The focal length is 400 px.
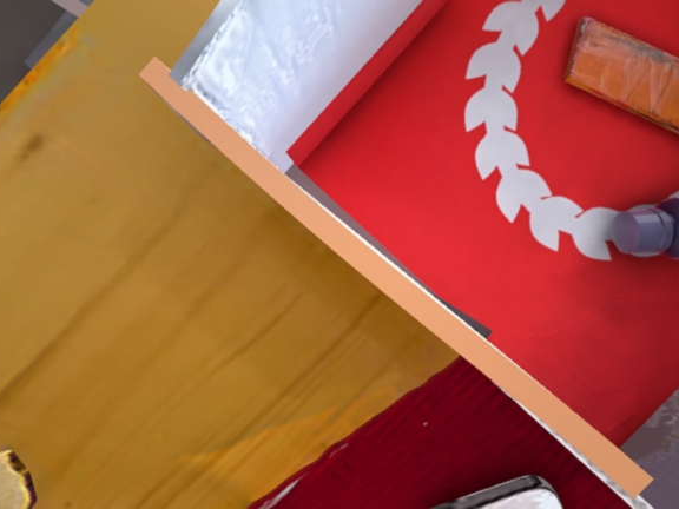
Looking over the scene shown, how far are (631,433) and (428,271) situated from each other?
123 millimetres

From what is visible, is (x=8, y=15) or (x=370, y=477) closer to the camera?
(x=370, y=477)

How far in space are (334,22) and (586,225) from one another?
148 mm

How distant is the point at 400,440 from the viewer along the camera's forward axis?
19.7 cm

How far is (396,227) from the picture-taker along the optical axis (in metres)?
0.19

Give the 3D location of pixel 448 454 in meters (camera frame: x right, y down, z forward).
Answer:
(0.054, 0.099, 0.196)

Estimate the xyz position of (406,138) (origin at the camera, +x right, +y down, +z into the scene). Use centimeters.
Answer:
(3.2, -5.5, 18.6)

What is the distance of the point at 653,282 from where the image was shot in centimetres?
18.5

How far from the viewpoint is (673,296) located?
18.4cm

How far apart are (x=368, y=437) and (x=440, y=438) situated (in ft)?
0.12

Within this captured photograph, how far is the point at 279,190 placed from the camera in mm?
78

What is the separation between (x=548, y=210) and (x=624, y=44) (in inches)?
3.12

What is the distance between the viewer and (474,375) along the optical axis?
194 mm

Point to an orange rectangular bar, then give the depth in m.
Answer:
[644,88], 0.177 m

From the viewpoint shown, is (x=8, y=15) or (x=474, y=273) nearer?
(x=474, y=273)

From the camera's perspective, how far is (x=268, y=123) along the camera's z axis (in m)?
0.12

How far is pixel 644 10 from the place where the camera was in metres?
0.18
